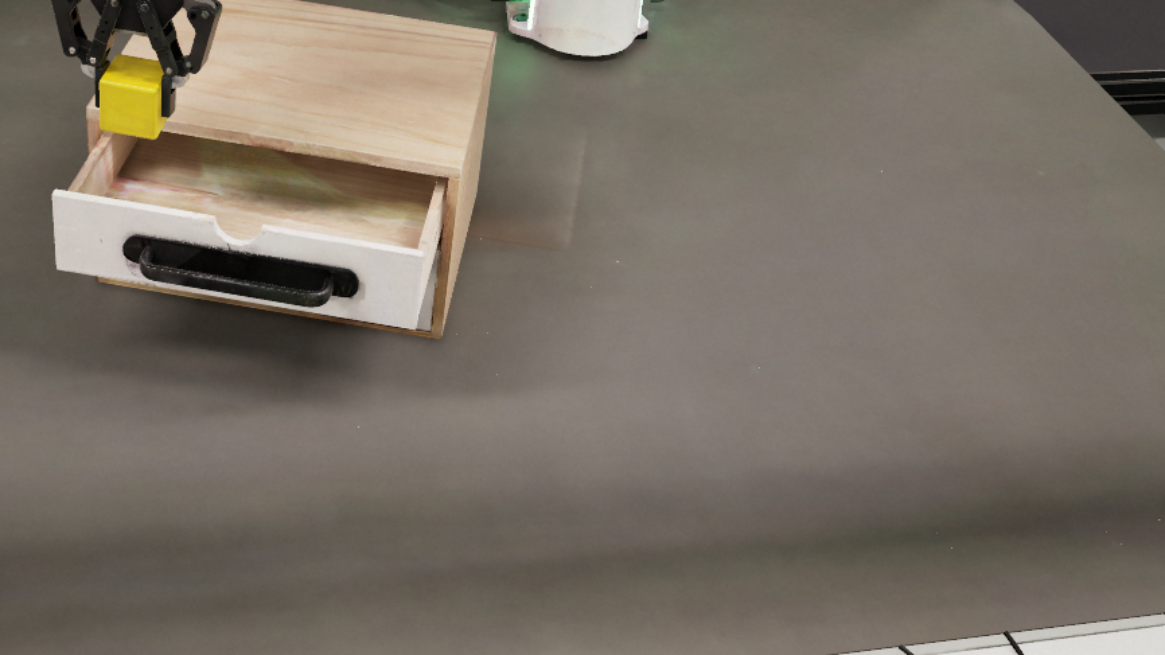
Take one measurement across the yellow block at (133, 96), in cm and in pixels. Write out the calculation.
True size ~ 6.8 cm
Edge pixels: (133, 56), (133, 135)
Size in pixels = 135 - 56 = 79 px
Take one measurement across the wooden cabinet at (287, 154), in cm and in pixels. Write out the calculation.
True size ~ 37.4 cm
Edge pixels: (86, 121), (477, 187)
Size in pixels = sqrt((477 - 86)**2 + (187 - 121)**2) = 397 px
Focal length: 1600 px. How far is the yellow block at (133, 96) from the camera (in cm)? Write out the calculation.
Depth = focal length * true size / size in pixels = 1600 * 6.8 / 79 = 137.7 cm
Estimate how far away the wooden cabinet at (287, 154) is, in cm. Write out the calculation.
Depth = focal length * true size / size in pixels = 1600 * 37.4 / 397 = 150.7 cm
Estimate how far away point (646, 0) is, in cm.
218.6
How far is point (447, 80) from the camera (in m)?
1.567
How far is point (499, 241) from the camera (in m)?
1.709
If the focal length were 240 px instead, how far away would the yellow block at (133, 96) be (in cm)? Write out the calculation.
Depth = focal length * true size / size in pixels = 240 * 6.8 / 79 = 20.7 cm
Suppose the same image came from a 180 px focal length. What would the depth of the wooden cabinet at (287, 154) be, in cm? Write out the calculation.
Depth = focal length * true size / size in pixels = 180 * 37.4 / 397 = 17.0 cm
